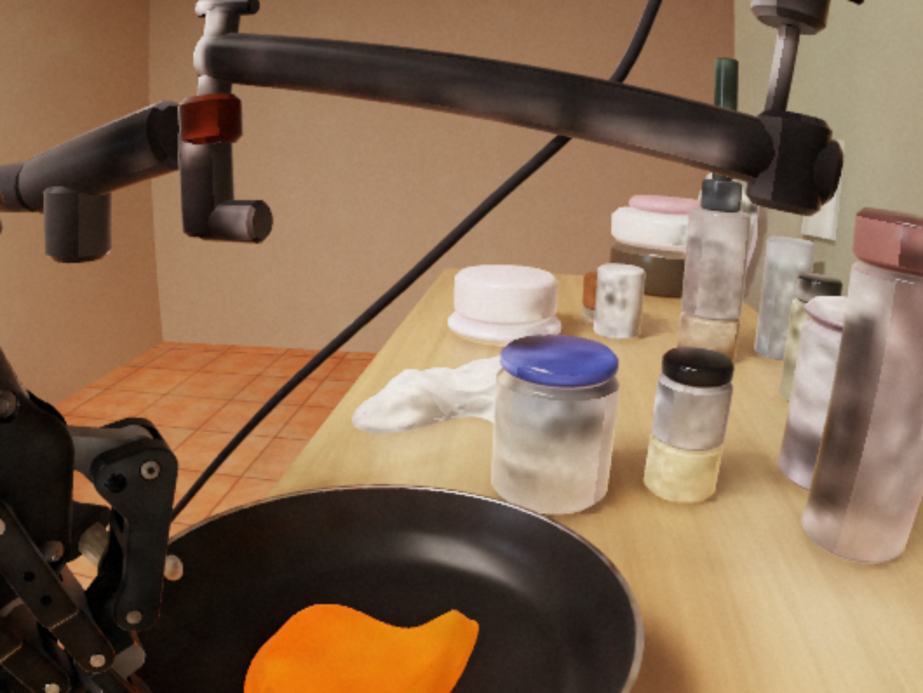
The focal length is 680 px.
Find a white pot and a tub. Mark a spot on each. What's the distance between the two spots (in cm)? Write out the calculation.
White pot: at (505, 314), depth ≈ 76.2 cm
Tub: at (572, 382), depth ≈ 38.9 cm
Gap in the image plane ≈ 6.4 cm
Depth gap = 76.2 - 38.9 = 37.3 cm
Straight-line distance = √(gap in the image plane² + depth gap²) = √(6.4² + 37.3²) = 37.8 cm
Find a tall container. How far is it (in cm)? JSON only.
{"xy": [899, 286], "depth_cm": 29.6}
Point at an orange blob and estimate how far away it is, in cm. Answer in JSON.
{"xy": [389, 690], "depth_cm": 22.2}
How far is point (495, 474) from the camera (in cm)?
43.8
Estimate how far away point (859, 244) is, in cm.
32.0
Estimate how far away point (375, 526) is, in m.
0.338
